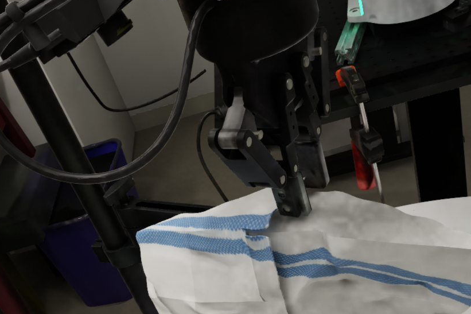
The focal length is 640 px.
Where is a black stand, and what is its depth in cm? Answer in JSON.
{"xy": [48, 104], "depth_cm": 58.6}
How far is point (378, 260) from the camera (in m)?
0.412
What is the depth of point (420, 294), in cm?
44.2
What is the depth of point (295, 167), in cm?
40.6
